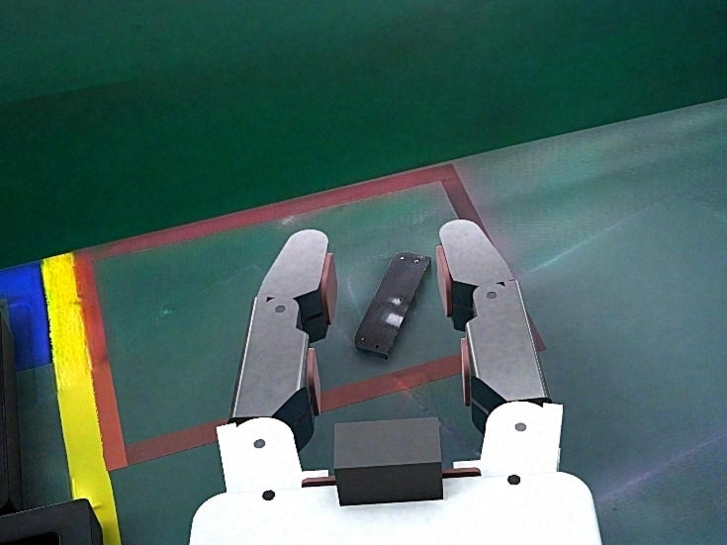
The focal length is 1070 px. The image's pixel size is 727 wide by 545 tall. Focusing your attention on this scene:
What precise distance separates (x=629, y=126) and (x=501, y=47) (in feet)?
0.393

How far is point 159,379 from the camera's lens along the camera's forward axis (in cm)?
57.3

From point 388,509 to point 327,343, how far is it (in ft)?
0.605

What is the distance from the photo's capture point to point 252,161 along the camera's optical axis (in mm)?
691

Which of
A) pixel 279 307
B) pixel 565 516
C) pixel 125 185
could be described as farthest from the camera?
pixel 125 185

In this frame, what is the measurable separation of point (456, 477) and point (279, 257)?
0.164 m

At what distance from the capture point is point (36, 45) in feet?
2.573

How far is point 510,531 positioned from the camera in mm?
396

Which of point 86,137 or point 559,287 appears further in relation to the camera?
point 86,137

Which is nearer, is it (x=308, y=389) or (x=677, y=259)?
(x=308, y=389)

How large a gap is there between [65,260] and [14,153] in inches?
4.48

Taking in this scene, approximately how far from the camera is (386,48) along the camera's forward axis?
2.507ft

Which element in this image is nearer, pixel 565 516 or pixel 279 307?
pixel 565 516

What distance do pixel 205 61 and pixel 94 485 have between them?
343 millimetres

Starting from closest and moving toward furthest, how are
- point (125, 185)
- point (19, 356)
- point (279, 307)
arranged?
point (279, 307), point (19, 356), point (125, 185)

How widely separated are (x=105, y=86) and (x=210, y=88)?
0.239 feet

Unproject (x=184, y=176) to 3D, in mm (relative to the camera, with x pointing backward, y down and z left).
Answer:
(-685, -61, 113)

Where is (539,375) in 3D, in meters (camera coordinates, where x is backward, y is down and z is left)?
(-0.457, 0.044, -0.076)

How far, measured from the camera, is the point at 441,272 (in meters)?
0.528

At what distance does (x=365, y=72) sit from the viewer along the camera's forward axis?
74.7 centimetres

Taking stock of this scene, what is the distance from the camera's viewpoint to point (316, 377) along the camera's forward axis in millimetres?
487

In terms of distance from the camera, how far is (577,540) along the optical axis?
0.391 meters

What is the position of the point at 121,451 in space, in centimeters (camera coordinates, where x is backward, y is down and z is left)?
(-54.4, 9.0, 12.2)
